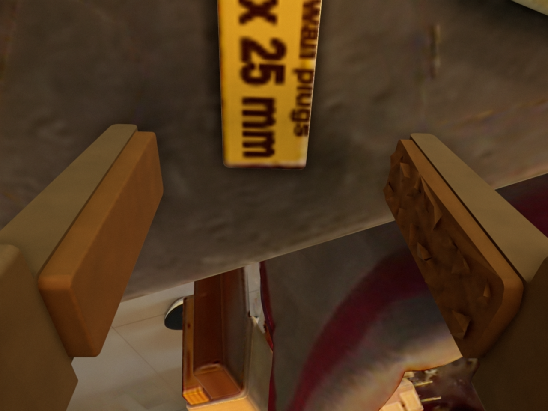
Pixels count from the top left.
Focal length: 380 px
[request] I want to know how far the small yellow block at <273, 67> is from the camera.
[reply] 67 mm
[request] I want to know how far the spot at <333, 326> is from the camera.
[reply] 191 mm
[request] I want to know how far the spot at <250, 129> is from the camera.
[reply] 74 mm
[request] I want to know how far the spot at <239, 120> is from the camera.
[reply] 73 mm
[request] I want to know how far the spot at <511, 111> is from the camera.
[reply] 82 mm
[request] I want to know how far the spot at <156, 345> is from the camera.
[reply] 1357 mm
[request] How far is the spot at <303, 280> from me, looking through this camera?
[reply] 259 mm
